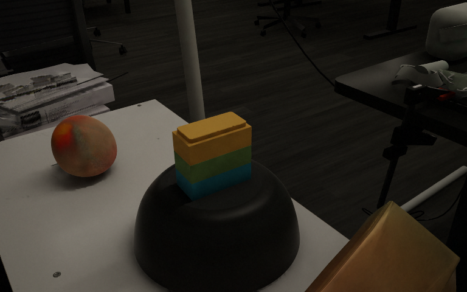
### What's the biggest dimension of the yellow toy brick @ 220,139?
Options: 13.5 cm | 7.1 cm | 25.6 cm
7.1 cm

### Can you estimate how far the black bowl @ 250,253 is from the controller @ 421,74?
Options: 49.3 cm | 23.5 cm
49.3 cm

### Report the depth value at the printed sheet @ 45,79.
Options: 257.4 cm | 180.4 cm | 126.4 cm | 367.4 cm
126.4 cm

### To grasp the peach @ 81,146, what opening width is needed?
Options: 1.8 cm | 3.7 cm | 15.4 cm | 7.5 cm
7.5 cm

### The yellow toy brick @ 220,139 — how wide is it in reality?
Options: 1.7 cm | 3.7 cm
3.7 cm

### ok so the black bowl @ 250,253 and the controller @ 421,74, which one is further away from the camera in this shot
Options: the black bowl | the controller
the controller

